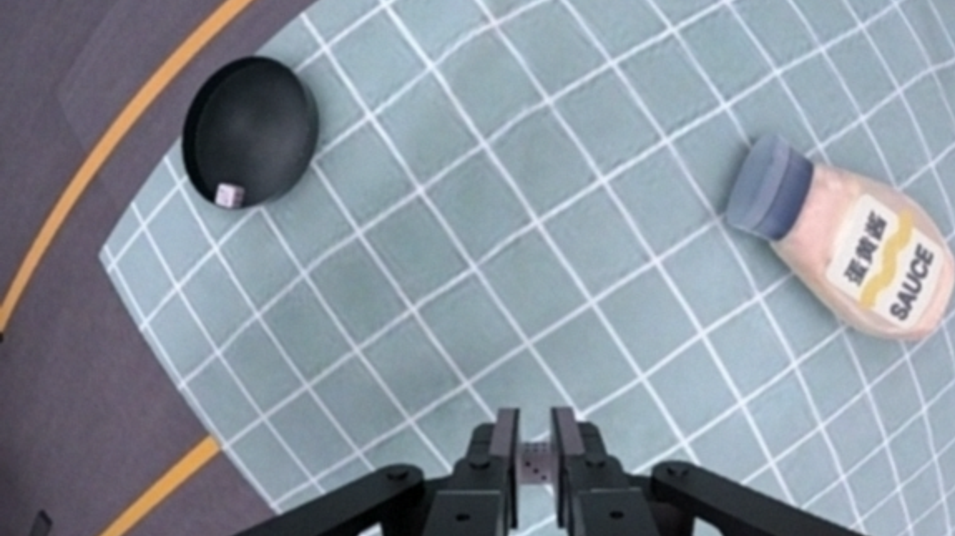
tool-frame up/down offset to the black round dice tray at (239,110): 5 inches up
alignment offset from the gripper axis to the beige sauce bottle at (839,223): 6 inches right, 3 inches up
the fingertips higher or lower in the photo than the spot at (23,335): lower
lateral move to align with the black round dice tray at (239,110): 6 inches left
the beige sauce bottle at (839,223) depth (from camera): 8 inches
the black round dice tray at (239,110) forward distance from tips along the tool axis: 4 inches
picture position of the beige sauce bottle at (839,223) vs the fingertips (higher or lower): higher
